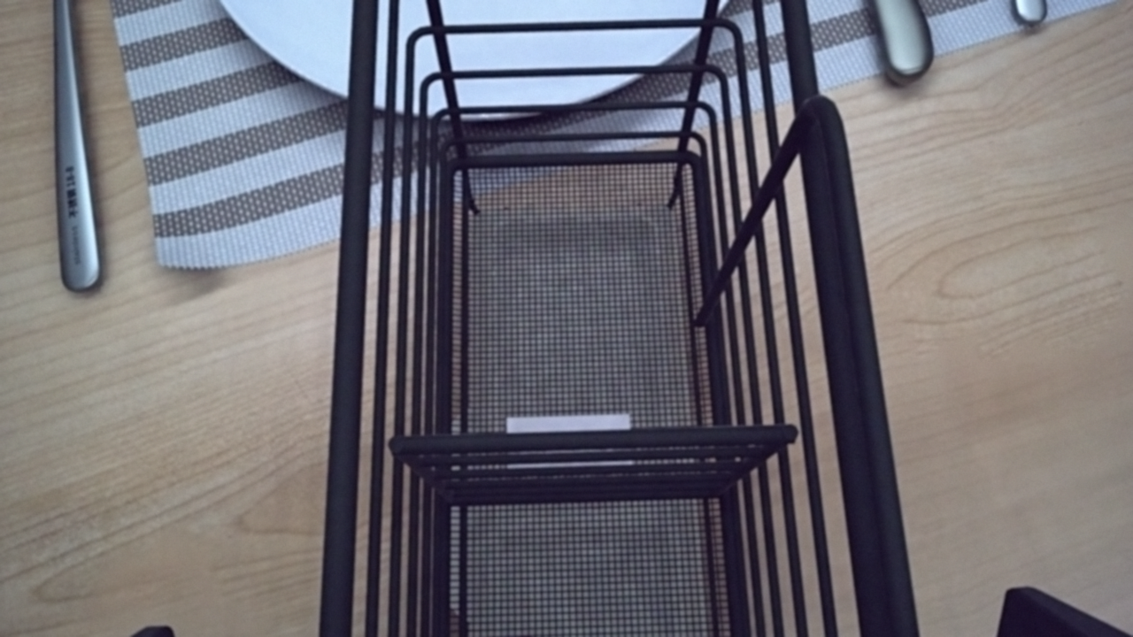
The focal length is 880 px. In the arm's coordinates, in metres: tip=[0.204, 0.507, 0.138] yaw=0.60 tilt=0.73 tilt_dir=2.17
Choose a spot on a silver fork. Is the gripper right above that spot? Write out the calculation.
Silver fork: pixel (74, 158)
Spot straight below the gripper: (578, 621)
Error right in the picture ≈ -0.157 m
Error up in the picture ≈ 0.149 m
Picture right, in the arm's axes = (cos(yaw), sin(yaw)) = (cos(0.60), sin(0.60)) = (0.825, 0.565)
Picture up, in the arm's axes = (-sin(yaw), cos(yaw)) = (-0.565, 0.825)
Move = error right × picture right + error up × picture up = -0.157 × (0.825, 0.565) + 0.149 × (-0.565, 0.825) = (-0.214, 0.034) m
Goal = tip + move = (0.204, 0.507) + (-0.214, 0.034) = (-0.010, 0.541) m
Length of the move = √((-0.214)² + 0.034²) = 0.217 m
Lined up (within 0.02 m)? 0.217 ≥ 0.02, so no
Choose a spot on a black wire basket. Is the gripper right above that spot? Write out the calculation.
Black wire basket: pixel (521, 471)
Spot straight below the gripper: (578, 621)
Error right in the picture ≈ -0.011 m
Error up in the picture ≈ 0.032 m
Picture right, in the arm's axes = (cos(yaw), sin(yaw)) = (cos(0.60), sin(0.60)) = (0.825, 0.565)
Picture up, in the arm's axes = (-sin(yaw), cos(yaw)) = (-0.565, 0.825)
Move = error right × picture right + error up × picture up = -0.011 × (0.825, 0.565) + 0.032 × (-0.565, 0.825) = (-0.027, 0.020) m
Goal = tip + move = (0.204, 0.507) + (-0.027, 0.020) = (0.177, 0.527) m
Length of the move = √((-0.027)² + 0.020²) = 0.034 m
Lined up (within 0.02 m)? 0.034 ≥ 0.02, so no
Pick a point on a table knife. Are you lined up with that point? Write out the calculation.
Table knife: pixel (906, 49)
Spot straight below the gripper: (578, 621)
Error right in the picture ≈ 0.117 m
Error up in the picture ≈ 0.177 m
Picture right, in the arm's axes = (cos(yaw), sin(yaw)) = (cos(0.60), sin(0.60)) = (0.825, 0.565)
Picture up, in the arm's axes = (-sin(yaw), cos(yaw)) = (-0.565, 0.825)
Move = error right × picture right + error up × picture up = 0.117 × (0.825, 0.565) + 0.177 × (-0.565, 0.825) = (-0.003, 0.212) m
Goal = tip + move = (0.204, 0.507) + (-0.003, 0.212) = (0.201, 0.719) m
Length of the move = √((-0.003)² + 0.212²) = 0.212 m
Lined up (within 0.02 m)? 0.212 ≥ 0.02, so no
